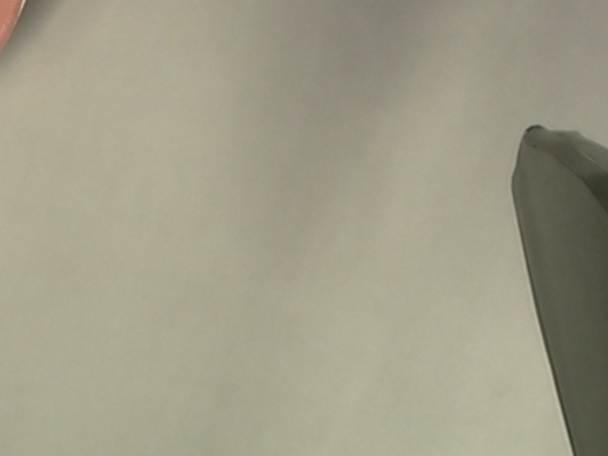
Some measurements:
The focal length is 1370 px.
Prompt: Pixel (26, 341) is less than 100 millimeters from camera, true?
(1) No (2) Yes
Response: (1) No

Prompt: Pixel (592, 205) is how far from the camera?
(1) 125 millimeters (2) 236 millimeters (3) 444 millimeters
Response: (1) 125 millimeters

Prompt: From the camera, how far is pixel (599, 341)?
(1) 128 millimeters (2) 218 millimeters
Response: (1) 128 millimeters

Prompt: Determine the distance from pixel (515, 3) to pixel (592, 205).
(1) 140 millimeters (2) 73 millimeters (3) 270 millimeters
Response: (1) 140 millimeters

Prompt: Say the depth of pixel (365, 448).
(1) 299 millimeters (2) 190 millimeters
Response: (1) 299 millimeters

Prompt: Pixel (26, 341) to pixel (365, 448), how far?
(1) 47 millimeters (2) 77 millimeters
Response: (2) 77 millimeters

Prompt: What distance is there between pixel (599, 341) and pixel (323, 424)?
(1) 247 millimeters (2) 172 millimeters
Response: (2) 172 millimeters

